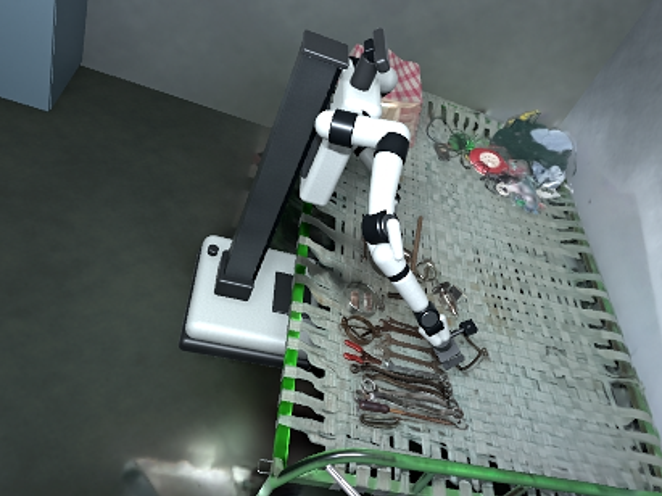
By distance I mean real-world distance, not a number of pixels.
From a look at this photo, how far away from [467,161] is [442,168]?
18.1cm

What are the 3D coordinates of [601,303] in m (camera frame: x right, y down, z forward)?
(1.125, 0.232, 2.495)

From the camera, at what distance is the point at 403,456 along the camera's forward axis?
4.987ft

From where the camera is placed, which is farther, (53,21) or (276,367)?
(53,21)

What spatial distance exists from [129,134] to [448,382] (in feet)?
6.337

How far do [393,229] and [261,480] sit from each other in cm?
106.3

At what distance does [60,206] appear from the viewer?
2605 millimetres

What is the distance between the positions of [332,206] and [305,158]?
0.465m

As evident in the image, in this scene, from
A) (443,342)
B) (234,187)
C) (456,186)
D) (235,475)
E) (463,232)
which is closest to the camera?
(443,342)

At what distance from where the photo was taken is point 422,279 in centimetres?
228.8

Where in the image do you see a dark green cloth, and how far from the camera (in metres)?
(517, 137), 3.076 metres

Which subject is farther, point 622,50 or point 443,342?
point 622,50

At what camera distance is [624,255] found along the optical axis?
2521 millimetres

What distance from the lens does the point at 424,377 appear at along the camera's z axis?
1.963 meters

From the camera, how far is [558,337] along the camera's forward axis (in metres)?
2.294

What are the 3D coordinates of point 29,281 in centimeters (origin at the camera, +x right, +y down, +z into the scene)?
(-106.2, 11.8, 233.8)

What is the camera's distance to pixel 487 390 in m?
2.014

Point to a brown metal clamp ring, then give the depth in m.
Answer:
[347,329], 1.971 m

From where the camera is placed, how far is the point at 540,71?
3098 mm
